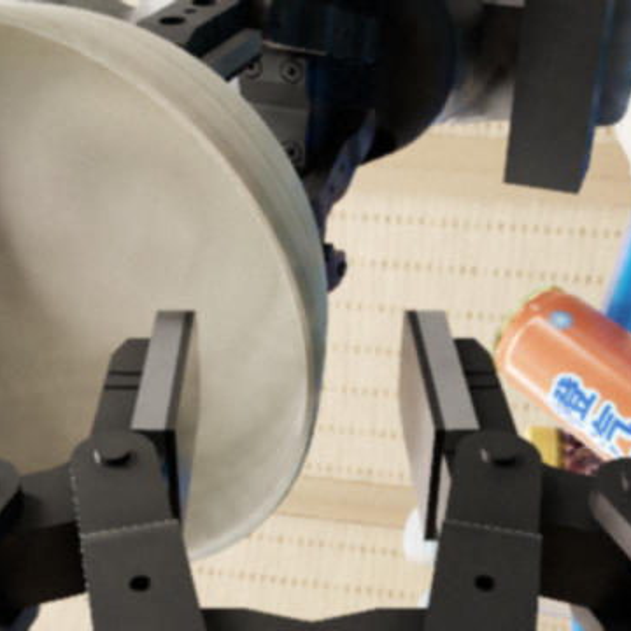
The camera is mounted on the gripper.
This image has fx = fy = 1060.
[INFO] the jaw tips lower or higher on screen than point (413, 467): higher
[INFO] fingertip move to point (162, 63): left: 2.3 centimeters, then up: 5.2 centimeters, then forward: 1.2 centimeters
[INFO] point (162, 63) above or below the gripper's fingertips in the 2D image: above
